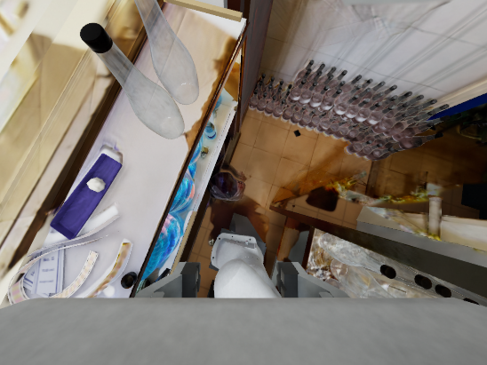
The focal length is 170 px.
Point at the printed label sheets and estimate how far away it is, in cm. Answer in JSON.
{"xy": [46, 270], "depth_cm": 42.4}
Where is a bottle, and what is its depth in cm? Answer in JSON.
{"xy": [180, 83], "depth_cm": 39.9}
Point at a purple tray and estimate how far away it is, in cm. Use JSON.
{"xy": [84, 201], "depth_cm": 45.7}
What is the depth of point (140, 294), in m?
0.08
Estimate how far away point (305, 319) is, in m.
0.06
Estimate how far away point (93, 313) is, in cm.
6.3
